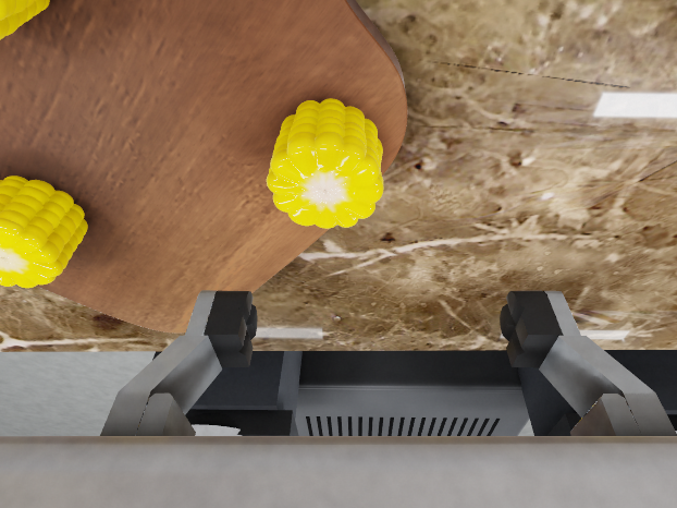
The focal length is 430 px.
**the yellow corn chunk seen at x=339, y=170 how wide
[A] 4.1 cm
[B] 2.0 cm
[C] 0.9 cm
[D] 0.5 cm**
A

